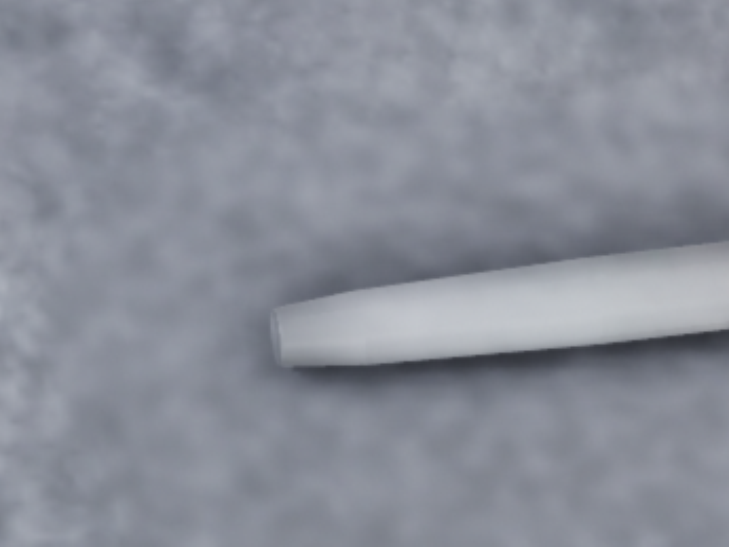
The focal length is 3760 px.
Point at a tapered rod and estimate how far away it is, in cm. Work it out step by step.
Pixel: (487, 311)
Edge pixels: (561, 262), (571, 346)
Size in pixels = √((571 - 561)² + (346 - 262)²) = 85 px
Physical size ≈ 1.2 cm
Depth = focal length · physical size / size in pixels = 3760 · 1.2 / 85 = 53.1 cm
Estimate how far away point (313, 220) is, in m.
0.535
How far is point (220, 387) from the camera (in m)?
0.522
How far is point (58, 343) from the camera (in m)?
0.522
